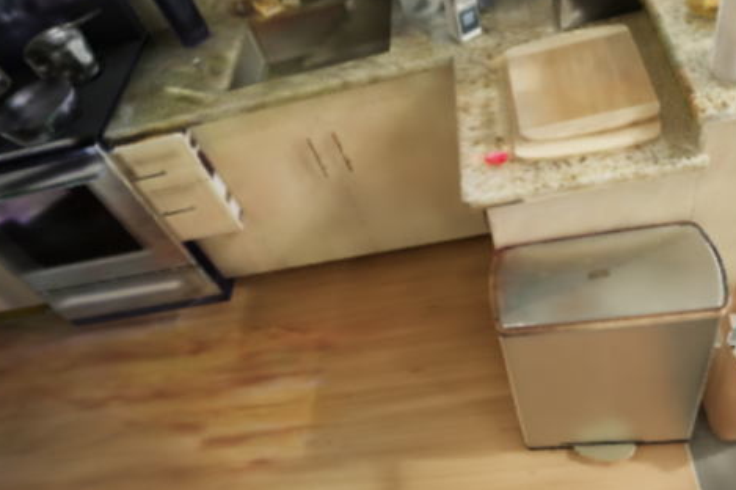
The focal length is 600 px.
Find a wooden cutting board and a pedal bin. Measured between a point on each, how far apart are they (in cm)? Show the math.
Wooden cutting board: at (597, 96), depth ≈ 134.7 cm
Pedal bin: at (589, 313), depth ≈ 129.6 cm
Gap across the image ≈ 48.4 cm
Depth gap = 134.7 − 129.6 = 5.1 cm
Straight-line distance = √(gap across the image² + depth gap²) = √(48.4² + 5.1²) = 48.7 cm
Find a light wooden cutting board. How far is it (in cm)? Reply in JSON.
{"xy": [652, 132], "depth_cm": 126.3}
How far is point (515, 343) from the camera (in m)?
1.368
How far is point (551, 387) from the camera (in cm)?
152.2
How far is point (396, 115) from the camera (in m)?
1.849
